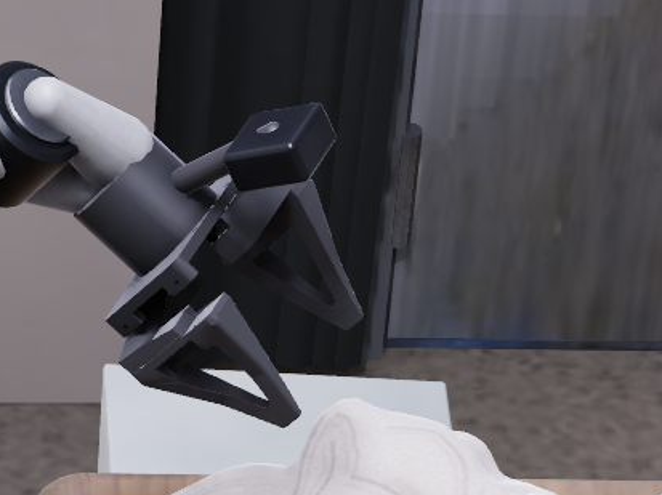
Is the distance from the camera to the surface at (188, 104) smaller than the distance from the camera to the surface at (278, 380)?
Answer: no
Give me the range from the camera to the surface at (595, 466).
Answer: 12.6 ft
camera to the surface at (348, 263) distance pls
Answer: 12.5 ft
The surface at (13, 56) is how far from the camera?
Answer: 11.9 ft
